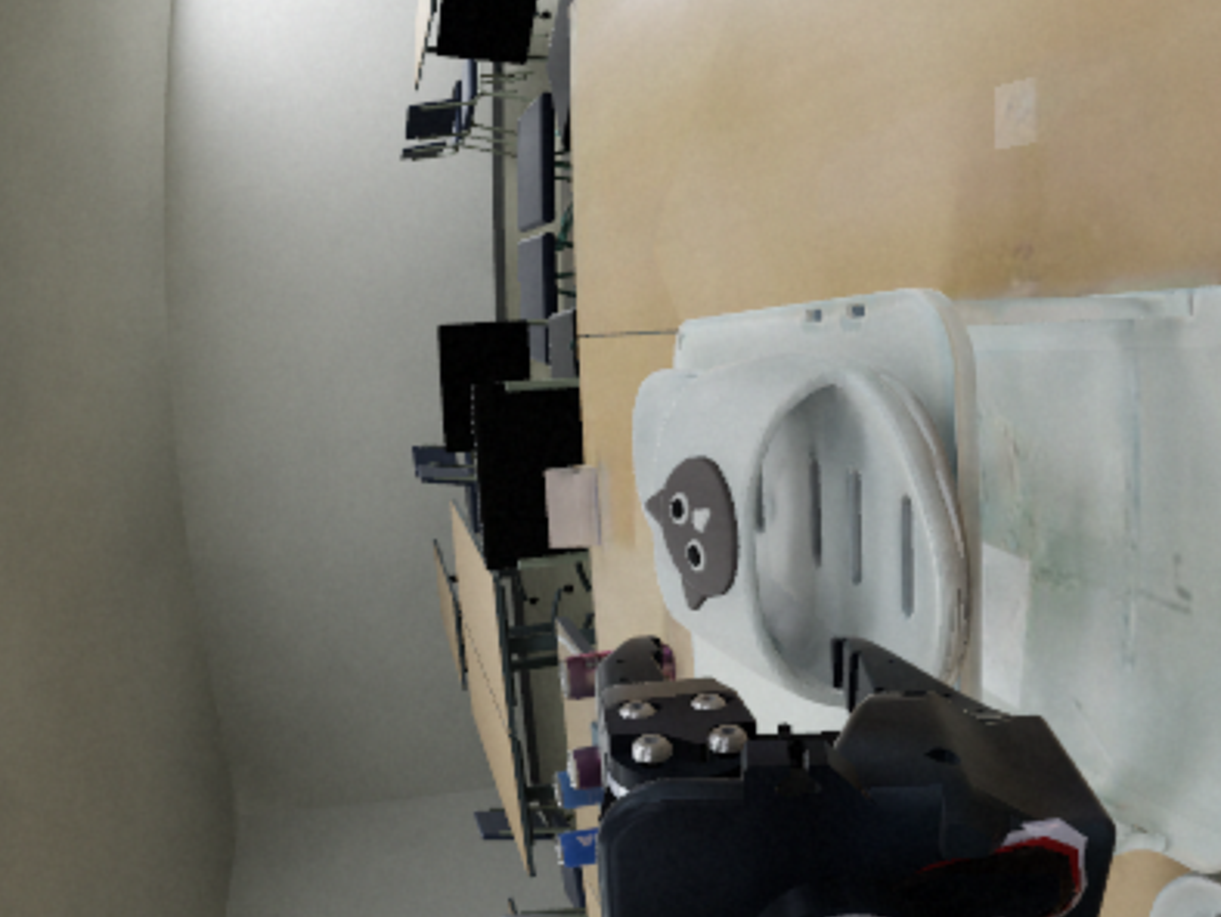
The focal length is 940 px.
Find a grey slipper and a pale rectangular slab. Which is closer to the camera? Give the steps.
Grey slipper: at (822, 515), depth: about 29.9 cm
Pale rectangular slab: at (565, 506), depth: about 138.5 cm
Compare the depths: 29.9 < 138.5
Closer to the camera: grey slipper
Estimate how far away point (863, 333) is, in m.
0.297
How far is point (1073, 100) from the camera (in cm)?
41.8
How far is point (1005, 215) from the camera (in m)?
0.477
